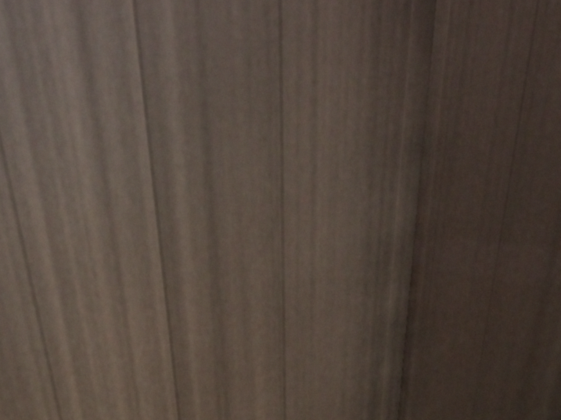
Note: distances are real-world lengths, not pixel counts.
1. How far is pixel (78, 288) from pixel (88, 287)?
1.0 cm
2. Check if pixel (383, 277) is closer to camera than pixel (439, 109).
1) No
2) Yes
1)
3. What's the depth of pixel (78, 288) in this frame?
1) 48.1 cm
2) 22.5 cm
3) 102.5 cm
3)
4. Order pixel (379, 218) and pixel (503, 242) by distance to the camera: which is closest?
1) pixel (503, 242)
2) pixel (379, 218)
1)
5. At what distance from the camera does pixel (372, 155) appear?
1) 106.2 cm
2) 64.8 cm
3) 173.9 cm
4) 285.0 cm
1)
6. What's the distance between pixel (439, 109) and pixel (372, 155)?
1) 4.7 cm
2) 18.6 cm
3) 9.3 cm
3)
